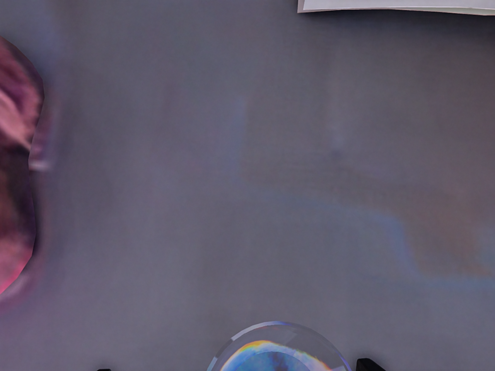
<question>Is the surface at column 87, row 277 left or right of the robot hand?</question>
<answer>left</answer>
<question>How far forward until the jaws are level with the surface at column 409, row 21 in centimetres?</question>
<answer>10.8 cm</answer>
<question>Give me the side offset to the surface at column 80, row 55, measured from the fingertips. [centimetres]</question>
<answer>left by 5.9 cm</answer>
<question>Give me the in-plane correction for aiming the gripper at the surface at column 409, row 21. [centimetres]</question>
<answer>right by 7.7 cm; up by 8.4 cm</answer>
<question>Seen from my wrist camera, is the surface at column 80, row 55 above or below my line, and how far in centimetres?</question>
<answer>up by 7.2 cm</answer>
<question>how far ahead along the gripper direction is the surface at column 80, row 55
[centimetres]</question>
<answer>10.1 cm</answer>
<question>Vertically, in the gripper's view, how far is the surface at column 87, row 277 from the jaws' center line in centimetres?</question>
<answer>up by 0.8 cm</answer>
